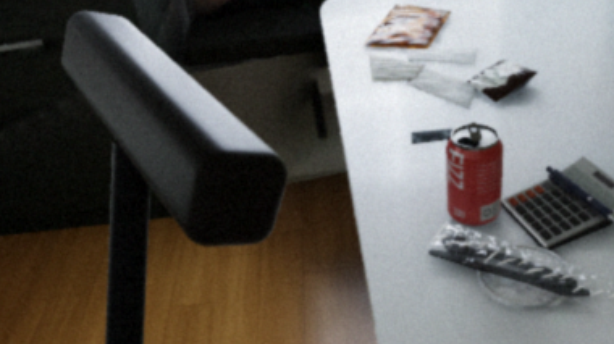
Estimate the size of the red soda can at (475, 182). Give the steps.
Physical size ~ 13.1 cm
Opposite edges: (475, 122), (475, 227)
Size in pixels = 227 - 122 = 105 px
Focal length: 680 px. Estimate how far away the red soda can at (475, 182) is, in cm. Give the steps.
Distance from the camera = focal length * physical size / size in pixels = 680 * 13.1 / 105 = 84.8 cm
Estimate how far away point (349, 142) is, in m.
1.07
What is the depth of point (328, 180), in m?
2.31
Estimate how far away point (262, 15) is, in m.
2.17
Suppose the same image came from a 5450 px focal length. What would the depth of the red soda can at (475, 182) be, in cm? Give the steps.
Distance from the camera = focal length * physical size / size in pixels = 5450 * 13.1 / 105 = 680.0 cm
